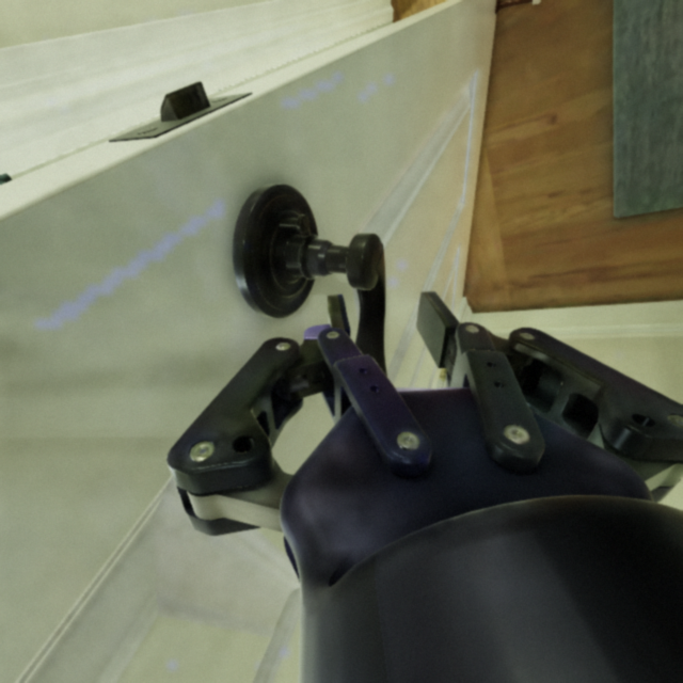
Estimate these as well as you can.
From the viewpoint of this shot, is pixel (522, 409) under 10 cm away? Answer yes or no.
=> Yes
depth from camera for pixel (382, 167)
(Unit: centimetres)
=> Approximately 27.6 cm
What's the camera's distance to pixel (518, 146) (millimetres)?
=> Approximately 846 mm
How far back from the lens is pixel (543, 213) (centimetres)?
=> Approximately 93.0 cm
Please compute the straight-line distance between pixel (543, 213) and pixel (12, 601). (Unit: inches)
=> Approximately 45.3 in
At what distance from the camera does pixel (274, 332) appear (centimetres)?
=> Approximately 18.1 cm
